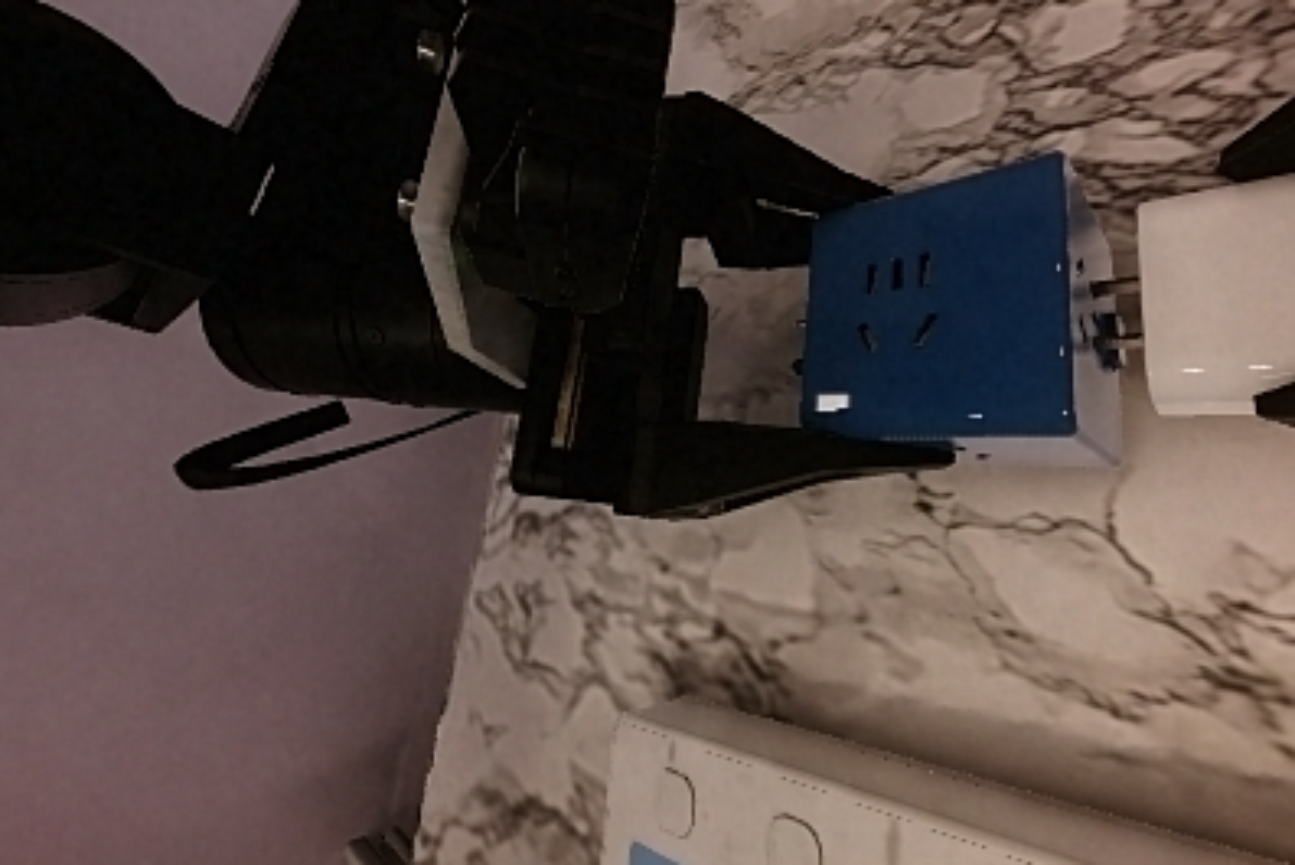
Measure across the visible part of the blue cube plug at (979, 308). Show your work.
Physical size ≈ 7.7 cm
Edges: (805, 308), (1115, 308)
Size in the image = 1115 - 805 = 310 px
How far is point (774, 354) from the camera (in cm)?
23.3
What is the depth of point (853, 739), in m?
0.18
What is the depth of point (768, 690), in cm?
20.0
